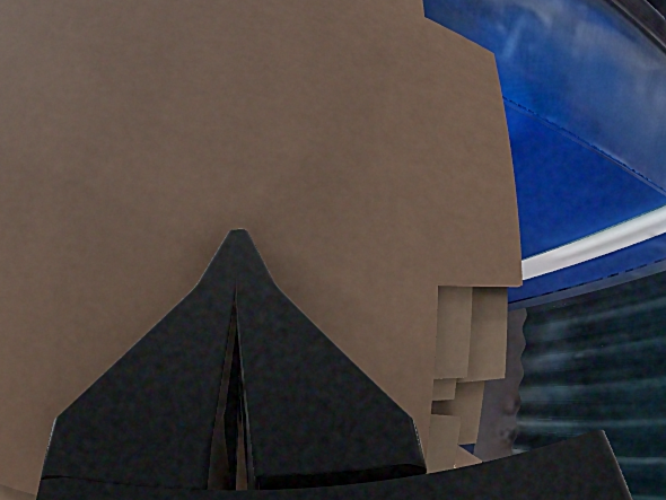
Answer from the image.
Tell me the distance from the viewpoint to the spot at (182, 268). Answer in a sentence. Looking through the camera, the spot at (182, 268) is about 113 mm away.
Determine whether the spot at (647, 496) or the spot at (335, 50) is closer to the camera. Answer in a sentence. Comparing the spot at (647, 496) and the spot at (335, 50), the smaller distance from the camera belongs to the spot at (335, 50).
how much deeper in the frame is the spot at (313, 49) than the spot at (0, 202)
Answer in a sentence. The camera's distance to the spot at (313, 49) is greater than its distance to the spot at (0, 202) by 53 mm.
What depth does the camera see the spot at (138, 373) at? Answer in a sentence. The spot at (138, 373) sits 55 mm from the camera.
